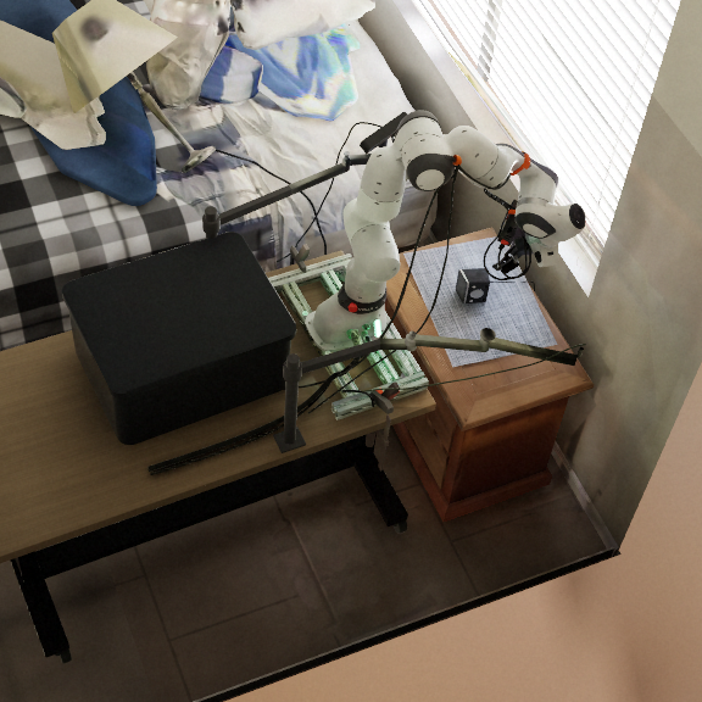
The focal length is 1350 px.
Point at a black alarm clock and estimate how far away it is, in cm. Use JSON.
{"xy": [469, 290], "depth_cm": 397.4}
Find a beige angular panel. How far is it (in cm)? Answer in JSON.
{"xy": [92, 34], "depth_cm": 396.2}
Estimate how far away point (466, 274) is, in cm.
396.5
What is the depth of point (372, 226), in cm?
345.4
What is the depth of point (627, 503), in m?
4.08
